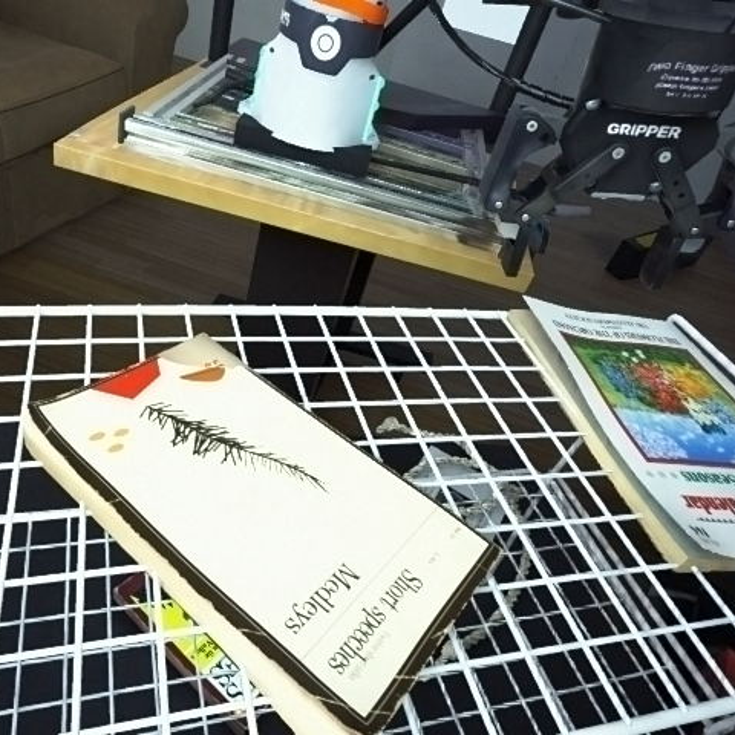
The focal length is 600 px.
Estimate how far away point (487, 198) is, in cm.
35.9
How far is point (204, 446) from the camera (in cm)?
25.6
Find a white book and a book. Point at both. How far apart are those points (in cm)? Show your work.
White book: pixel (356, 602), depth ≈ 21.3 cm
Book: pixel (706, 454), depth ≈ 32.7 cm
Gap across the image ≈ 20.9 cm
Depth gap = 32.7 - 21.3 = 11.4 cm
Straight-line distance = sqrt(gap across the image^2 + depth gap^2) = sqrt(20.9^2 + 11.4^2) = 23.8 cm
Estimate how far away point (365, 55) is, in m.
0.677
